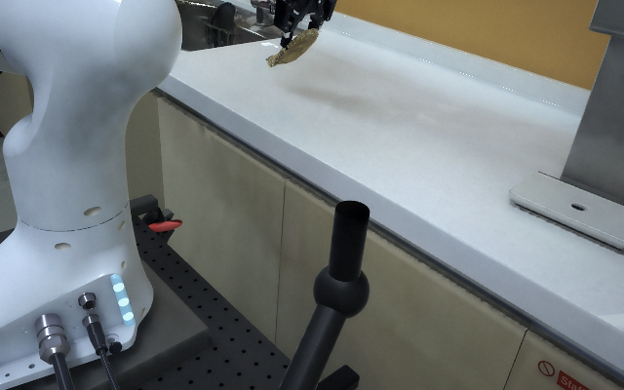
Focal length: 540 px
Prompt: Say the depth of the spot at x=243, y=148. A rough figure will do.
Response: 1.06 m.

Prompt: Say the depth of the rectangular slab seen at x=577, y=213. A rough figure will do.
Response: 0.74 m.

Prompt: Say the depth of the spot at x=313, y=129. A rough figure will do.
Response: 0.97 m.

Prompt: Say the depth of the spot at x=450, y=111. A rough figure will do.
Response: 1.09 m.

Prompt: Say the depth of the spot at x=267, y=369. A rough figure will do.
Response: 0.65 m.

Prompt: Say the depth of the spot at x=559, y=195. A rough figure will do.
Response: 0.78 m.

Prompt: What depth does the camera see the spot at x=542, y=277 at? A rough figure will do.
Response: 0.65 m.

